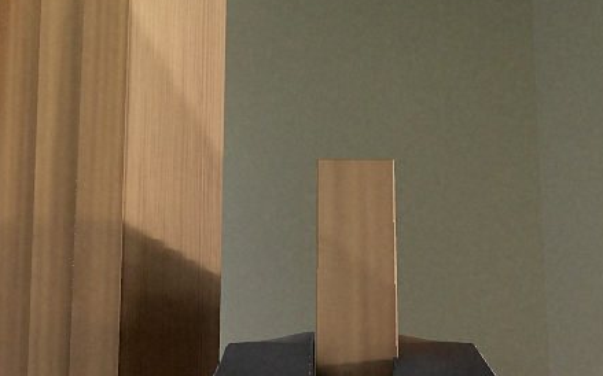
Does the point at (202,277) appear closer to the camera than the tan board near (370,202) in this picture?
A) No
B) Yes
A)
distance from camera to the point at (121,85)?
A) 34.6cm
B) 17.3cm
B)
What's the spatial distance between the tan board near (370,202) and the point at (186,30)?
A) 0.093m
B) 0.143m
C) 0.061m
B)
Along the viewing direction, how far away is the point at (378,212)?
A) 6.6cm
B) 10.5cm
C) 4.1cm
B)
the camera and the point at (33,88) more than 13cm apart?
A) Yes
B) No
A)
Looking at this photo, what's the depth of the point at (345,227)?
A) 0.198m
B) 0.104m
B)
